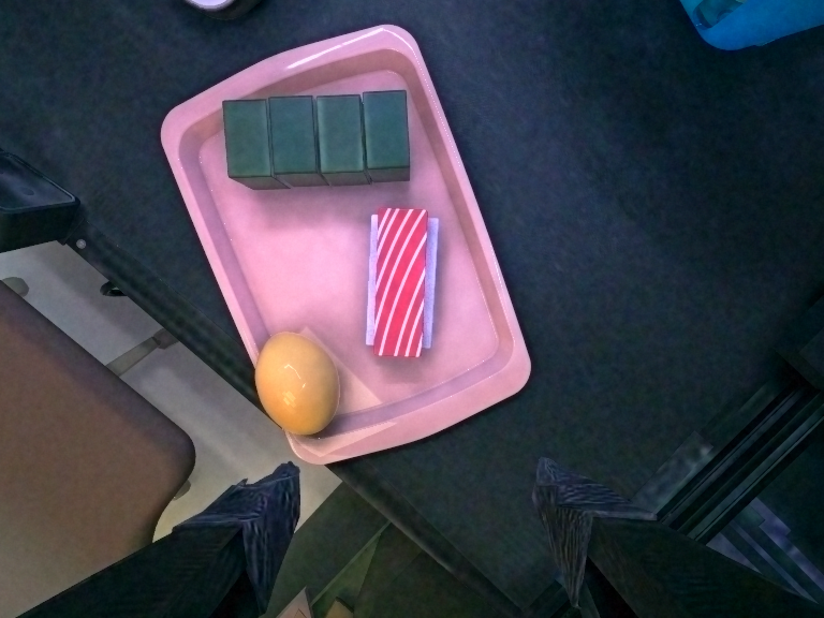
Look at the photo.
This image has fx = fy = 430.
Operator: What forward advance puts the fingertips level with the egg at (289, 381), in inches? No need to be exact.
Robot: 4
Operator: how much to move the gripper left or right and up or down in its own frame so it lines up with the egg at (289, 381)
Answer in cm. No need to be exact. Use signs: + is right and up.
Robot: [-6, -3]
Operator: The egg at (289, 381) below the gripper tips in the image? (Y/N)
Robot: N
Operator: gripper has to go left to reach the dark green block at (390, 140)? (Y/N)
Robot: Y
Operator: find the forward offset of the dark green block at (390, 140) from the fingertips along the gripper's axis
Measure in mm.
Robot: 136
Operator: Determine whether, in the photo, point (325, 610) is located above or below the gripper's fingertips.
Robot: below
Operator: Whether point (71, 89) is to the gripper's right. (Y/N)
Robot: N
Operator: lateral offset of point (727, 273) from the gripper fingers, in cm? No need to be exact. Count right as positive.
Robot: 19
